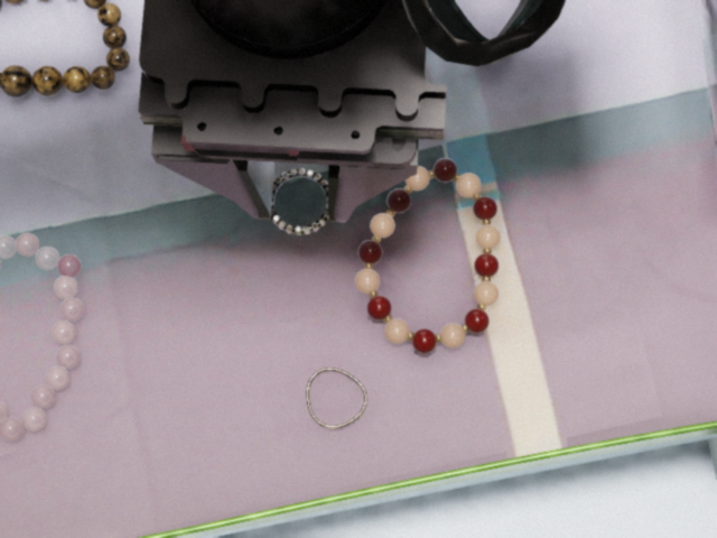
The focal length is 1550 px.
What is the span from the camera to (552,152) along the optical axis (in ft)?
1.730

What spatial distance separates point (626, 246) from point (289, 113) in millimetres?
163

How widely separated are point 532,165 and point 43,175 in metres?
0.166

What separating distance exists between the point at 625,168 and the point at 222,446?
0.165 meters

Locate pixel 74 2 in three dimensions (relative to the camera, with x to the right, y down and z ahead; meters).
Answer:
(-0.098, -0.092, 0.537)

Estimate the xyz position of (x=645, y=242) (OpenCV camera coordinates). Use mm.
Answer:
(97, -9, 521)

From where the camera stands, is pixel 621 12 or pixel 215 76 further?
pixel 621 12

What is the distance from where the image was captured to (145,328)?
1.698ft

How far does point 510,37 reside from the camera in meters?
0.389

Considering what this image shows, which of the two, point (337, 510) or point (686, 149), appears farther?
point (686, 149)

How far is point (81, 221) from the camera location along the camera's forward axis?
0.524m

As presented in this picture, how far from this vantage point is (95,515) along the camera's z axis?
507 millimetres

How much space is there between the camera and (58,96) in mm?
531

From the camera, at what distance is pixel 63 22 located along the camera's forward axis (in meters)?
0.535

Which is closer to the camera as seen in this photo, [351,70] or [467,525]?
[351,70]

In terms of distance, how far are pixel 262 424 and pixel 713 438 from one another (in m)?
0.147

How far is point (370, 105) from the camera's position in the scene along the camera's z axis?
1.323 ft
